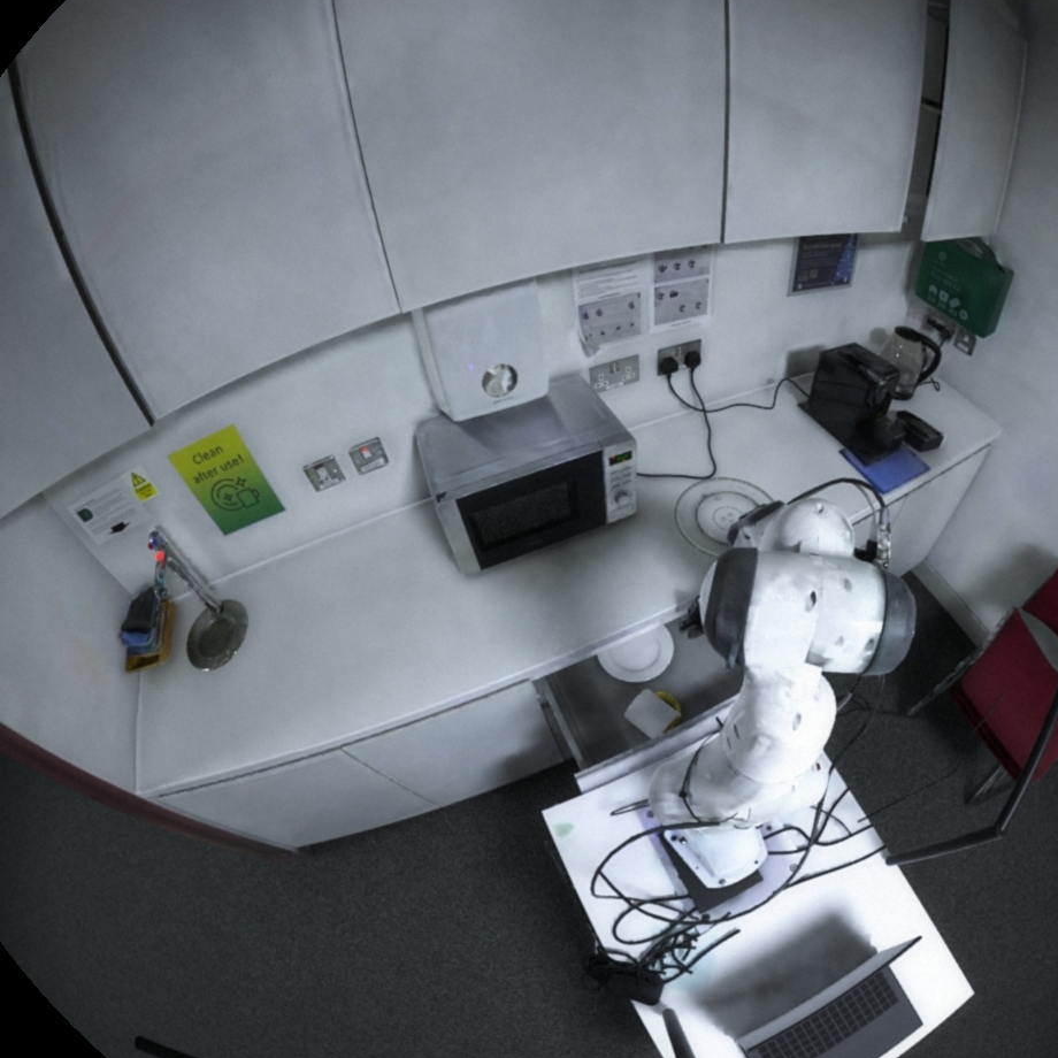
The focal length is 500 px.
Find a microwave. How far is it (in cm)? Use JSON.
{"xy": [504, 498], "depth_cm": 101.7}
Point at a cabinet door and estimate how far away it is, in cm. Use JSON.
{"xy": [211, 108], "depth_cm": 36.1}
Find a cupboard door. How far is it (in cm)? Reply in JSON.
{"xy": [978, 143], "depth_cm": 78.8}
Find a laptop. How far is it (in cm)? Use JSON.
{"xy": [853, 1012], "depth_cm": 51.3}
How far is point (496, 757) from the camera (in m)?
1.266
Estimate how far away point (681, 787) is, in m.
0.565
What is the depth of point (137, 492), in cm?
88.3
